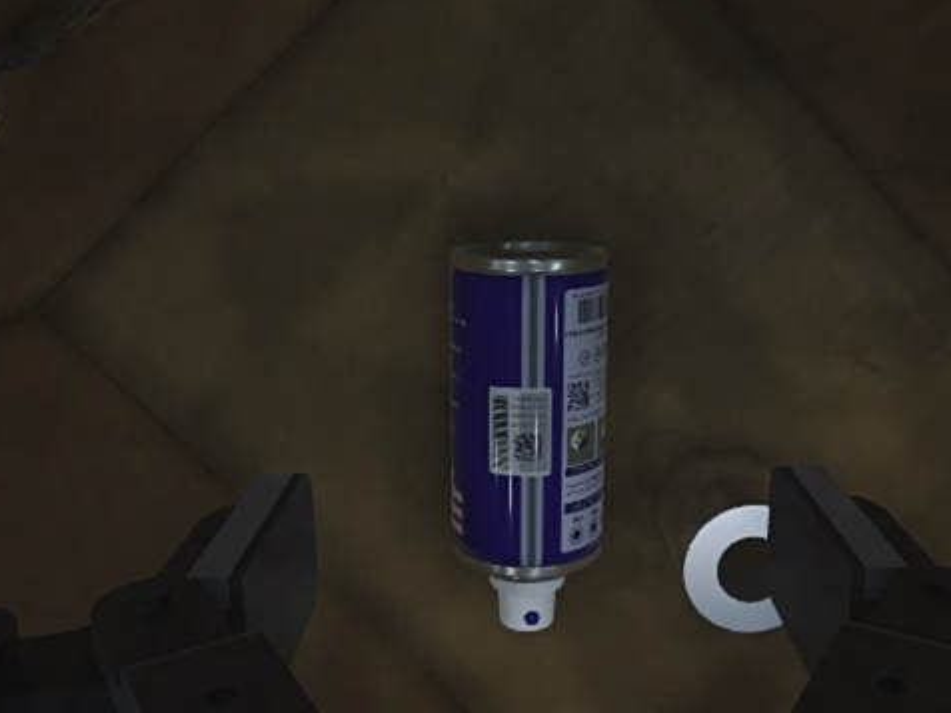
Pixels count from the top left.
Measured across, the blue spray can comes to 4.4 centimeters.
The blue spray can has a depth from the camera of 27.5 centimeters.
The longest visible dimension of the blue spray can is 11.6 centimeters.
